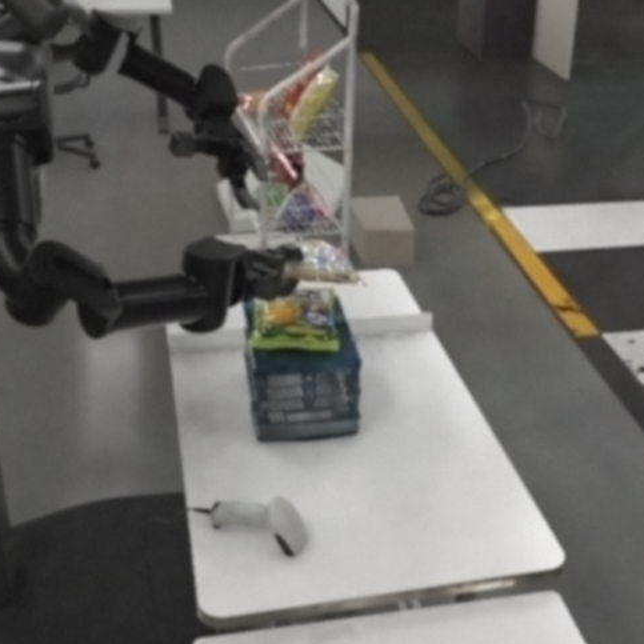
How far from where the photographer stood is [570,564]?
2.727 metres

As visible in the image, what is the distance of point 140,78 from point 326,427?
90.9 cm

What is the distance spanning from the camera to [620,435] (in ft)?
10.807

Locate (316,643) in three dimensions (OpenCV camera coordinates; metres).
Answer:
(-0.009, 0.493, 1.528)

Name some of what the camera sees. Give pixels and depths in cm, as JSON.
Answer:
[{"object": "white divider strip", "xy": [367, 331], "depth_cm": 232.7}, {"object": "dark teal crate", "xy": [336, 359], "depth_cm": 188.9}, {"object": "green snack bag", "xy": [318, 331], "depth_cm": 190.2}, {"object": "yellow snack bag", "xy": [322, 86], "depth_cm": 300.9}]

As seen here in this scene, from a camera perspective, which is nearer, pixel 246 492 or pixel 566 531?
pixel 246 492

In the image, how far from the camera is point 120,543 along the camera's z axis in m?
2.367

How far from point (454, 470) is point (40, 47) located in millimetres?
1028

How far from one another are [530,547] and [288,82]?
5.493 ft

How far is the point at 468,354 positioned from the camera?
3.794 m

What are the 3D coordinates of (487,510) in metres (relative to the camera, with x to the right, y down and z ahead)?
(0.290, 0.330, 1.747)

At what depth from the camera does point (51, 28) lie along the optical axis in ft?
5.476

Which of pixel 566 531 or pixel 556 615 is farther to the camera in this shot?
pixel 566 531

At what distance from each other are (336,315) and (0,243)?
79.1 centimetres

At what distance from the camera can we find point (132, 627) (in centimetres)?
212.0

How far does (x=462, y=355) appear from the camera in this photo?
12.419 ft

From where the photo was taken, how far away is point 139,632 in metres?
2.106

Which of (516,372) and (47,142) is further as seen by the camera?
(516,372)
